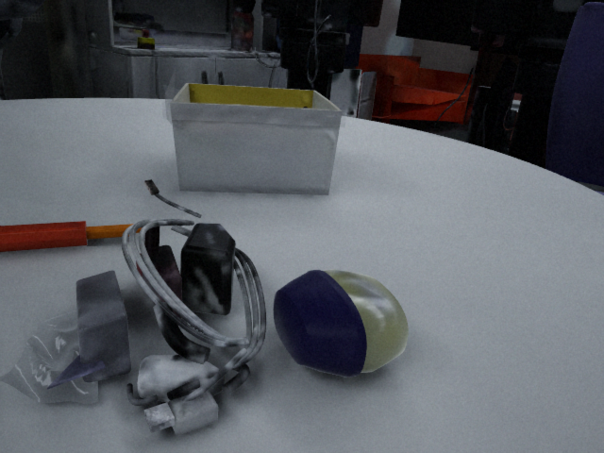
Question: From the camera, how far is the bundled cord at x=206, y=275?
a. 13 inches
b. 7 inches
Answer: a.

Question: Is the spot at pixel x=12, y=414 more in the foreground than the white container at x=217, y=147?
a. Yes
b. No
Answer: a.

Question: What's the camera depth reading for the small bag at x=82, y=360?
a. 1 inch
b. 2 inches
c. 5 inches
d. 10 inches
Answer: d.

